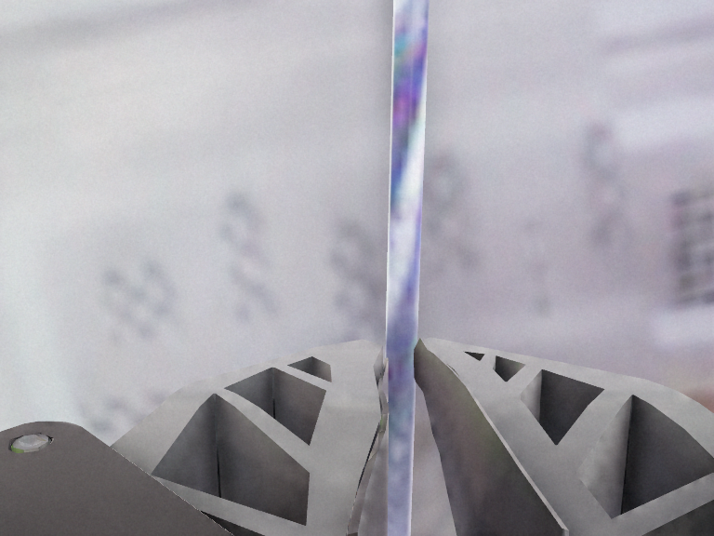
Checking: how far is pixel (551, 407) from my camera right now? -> 9.1 centimeters
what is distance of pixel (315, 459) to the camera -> 6.5 centimeters
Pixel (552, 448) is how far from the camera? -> 6.7 centimeters
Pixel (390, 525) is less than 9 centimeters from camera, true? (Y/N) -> N
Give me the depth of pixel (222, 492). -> 8.2 centimeters
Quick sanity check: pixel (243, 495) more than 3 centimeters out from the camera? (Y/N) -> Y
